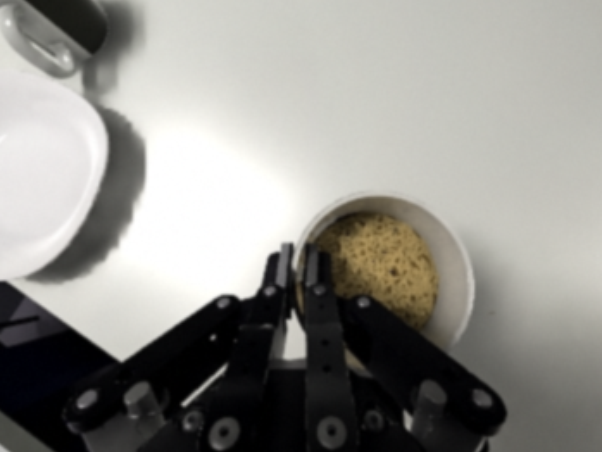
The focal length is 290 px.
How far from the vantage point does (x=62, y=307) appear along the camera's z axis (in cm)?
33.3

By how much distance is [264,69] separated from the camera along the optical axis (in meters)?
0.334

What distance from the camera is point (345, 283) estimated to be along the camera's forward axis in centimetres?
17.1

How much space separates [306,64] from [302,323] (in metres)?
0.298

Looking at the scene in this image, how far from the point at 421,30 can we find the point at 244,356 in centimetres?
38.0

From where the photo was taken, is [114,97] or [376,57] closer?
[376,57]

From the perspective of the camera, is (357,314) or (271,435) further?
(357,314)

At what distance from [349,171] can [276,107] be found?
0.360ft

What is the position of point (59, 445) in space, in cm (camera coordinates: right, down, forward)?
(-33.9, 31.0, 45.2)

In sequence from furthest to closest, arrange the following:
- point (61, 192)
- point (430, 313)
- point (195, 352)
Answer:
point (61, 192)
point (430, 313)
point (195, 352)

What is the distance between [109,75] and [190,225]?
8.21 inches

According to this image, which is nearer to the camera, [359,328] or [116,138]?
[359,328]

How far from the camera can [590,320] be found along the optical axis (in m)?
0.273

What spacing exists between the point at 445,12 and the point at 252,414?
16.46 inches

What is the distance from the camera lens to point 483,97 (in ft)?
0.997

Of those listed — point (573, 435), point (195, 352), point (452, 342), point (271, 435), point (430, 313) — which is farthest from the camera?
point (573, 435)

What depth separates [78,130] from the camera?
0.336 metres

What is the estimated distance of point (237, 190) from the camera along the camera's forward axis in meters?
0.324

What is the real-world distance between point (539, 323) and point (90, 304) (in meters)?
0.458

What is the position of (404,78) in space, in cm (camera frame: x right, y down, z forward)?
(11.7, -16.5, 31.6)

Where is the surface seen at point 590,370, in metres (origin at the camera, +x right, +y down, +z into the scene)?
(0.277, 0.136, 0.269)

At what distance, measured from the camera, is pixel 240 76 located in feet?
1.105

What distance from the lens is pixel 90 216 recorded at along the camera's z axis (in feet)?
1.114
